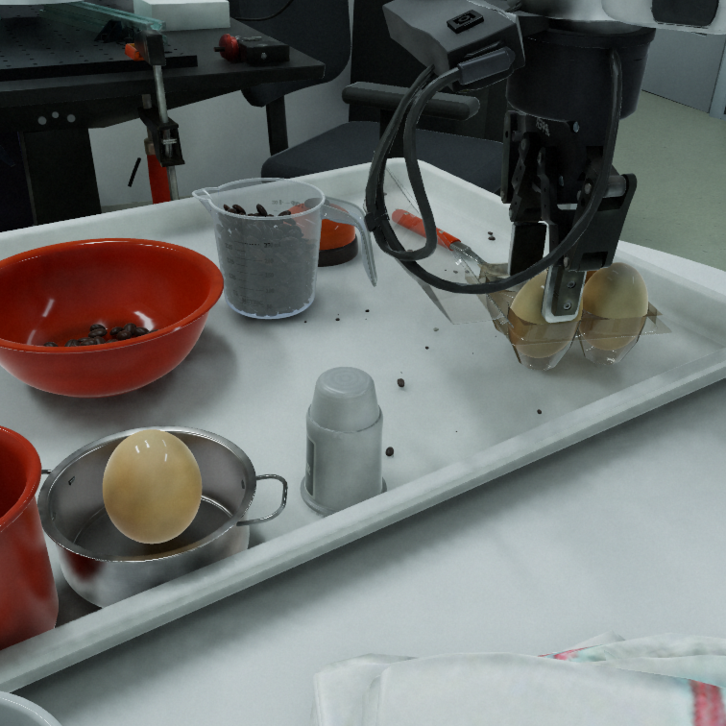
[INFO] true distance the small grey shaker at (332, 473) to the egg at (142, 484) (cm): 9.8
[INFO] true distance the clear container at (263, 254) to the point at (638, 676) (cm): 39.6
[INFO] true distance the point at (146, 665) to the point at (512, 584) (cm): 17.1
[INFO] true distance the point at (61, 472) to the point at (684, 431) (cm): 36.0
[INFO] true distance the point at (554, 372) to the point at (364, 125) (cm): 157.8
[INFO] the small grey shaker at (332, 473) depth from viewpoint (cm): 42.2
[INFO] closer to viewer the point at (61, 472) vs the clear container at (263, 254): point at (61, 472)
[INFO] which farther the point at (364, 125) or the egg at (142, 484): point at (364, 125)
